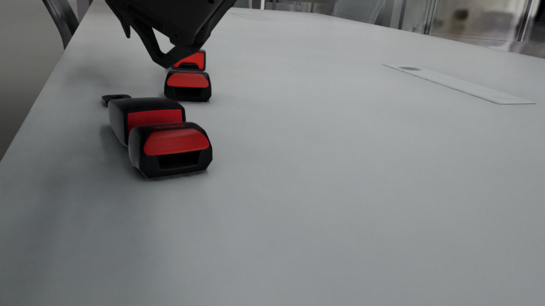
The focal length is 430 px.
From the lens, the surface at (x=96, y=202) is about 25.5 cm away.
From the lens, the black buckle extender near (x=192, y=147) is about 29.4 cm away.
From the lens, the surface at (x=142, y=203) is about 25.8 cm away.
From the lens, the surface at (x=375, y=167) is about 34.4 cm away.
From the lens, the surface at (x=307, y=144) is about 38.1 cm away.
